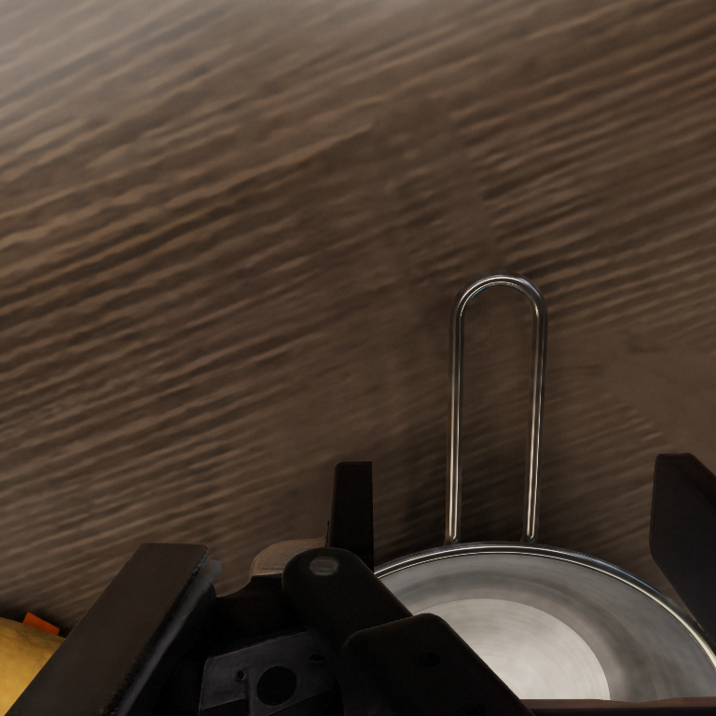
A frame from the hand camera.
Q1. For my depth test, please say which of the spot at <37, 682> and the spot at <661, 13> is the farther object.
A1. The spot at <661, 13>.

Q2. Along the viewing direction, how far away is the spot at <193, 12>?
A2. About 20.0cm.

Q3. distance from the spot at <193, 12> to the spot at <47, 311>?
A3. About 8.4cm.

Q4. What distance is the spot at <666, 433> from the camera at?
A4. About 22.8cm.

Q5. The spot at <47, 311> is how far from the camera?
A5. About 22.0cm.

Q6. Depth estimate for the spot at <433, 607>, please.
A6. About 24.1cm.

